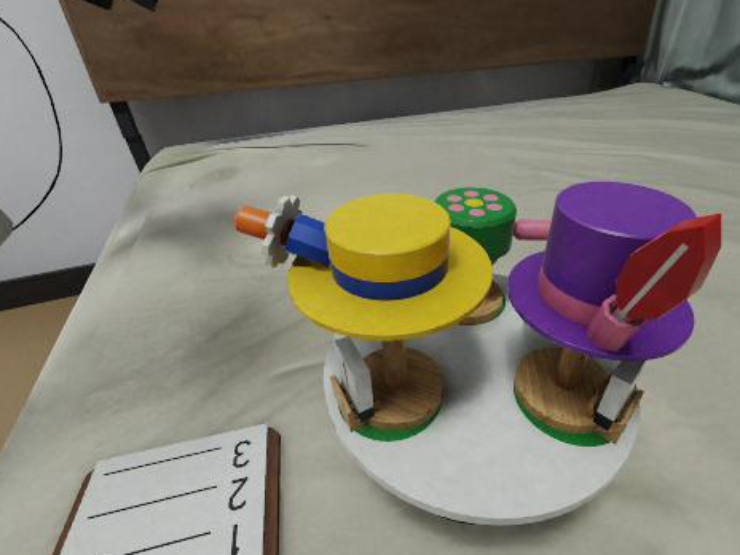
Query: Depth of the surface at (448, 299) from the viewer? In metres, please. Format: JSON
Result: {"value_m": 0.148}
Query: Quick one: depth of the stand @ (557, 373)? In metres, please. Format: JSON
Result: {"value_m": 0.200}
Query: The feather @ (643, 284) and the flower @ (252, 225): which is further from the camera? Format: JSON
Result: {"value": "flower"}
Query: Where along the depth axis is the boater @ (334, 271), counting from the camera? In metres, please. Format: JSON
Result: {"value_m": 0.159}
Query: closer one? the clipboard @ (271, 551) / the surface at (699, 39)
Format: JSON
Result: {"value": "clipboard @ (271, 551)"}
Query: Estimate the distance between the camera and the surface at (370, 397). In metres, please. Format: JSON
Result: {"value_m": 0.188}
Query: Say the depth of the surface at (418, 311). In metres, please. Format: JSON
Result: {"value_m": 0.143}
